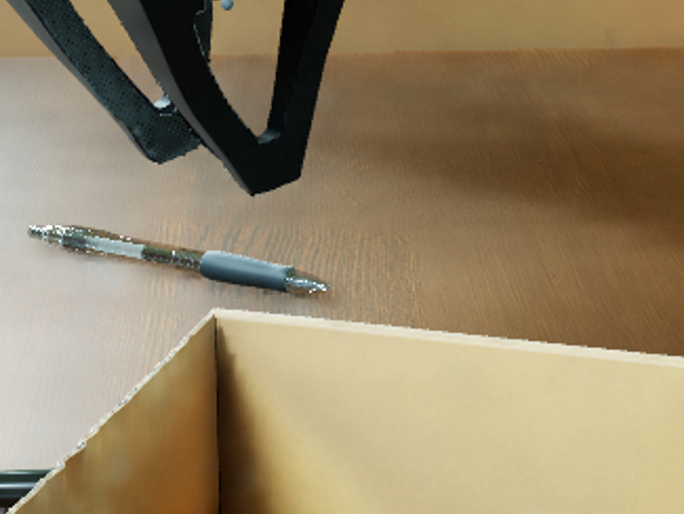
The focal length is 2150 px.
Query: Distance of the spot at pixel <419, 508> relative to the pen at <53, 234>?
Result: 15.5 inches
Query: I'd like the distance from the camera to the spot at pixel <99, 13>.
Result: 48.2 inches
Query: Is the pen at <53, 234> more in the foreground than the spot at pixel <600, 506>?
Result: nope
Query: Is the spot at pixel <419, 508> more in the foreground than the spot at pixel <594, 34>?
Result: yep
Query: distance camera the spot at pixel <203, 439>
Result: 21.2 inches
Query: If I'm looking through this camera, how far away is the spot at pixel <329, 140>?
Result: 41.8 inches
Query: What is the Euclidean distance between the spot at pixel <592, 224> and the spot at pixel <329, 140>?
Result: 7.1 inches
